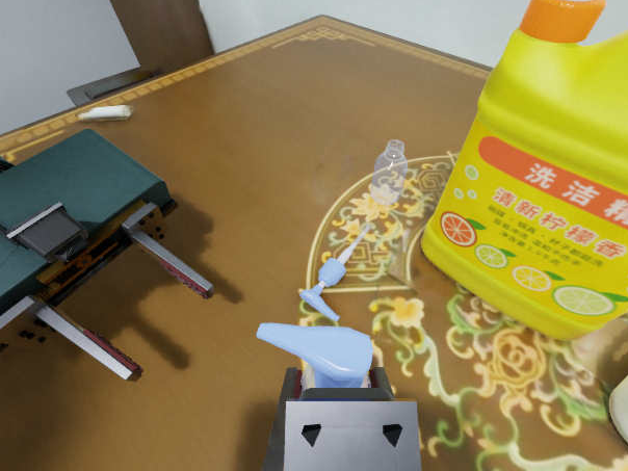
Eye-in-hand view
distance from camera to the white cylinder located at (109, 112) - 45.5 cm
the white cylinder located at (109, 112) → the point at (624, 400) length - 65.1 cm
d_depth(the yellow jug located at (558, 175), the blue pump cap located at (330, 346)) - 6.0 cm
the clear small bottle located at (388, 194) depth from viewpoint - 32.3 cm
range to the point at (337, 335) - 9.9 cm
